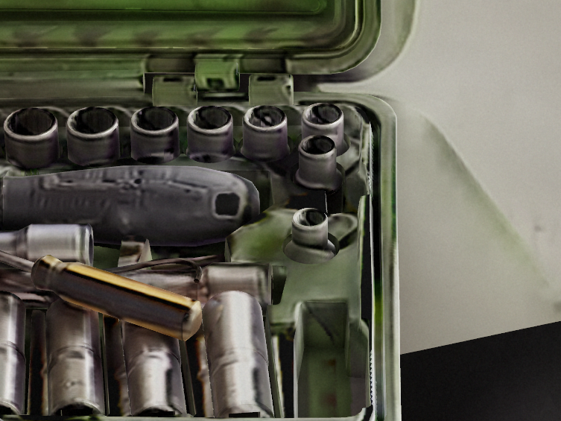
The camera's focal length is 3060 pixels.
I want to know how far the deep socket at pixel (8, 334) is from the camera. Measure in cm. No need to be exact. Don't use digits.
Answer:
one hundred twenty-six centimetres
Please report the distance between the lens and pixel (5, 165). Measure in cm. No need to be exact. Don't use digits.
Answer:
one hundred thirty-six centimetres
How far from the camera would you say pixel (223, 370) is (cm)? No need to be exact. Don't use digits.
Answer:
one hundred twenty-four centimetres
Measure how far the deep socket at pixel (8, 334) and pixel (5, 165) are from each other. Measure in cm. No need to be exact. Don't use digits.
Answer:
thirteen centimetres
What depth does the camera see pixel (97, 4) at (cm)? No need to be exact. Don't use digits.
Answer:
one hundred forty centimetres
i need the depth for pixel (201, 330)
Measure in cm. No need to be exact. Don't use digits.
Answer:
one hundred twenty-seven centimetres
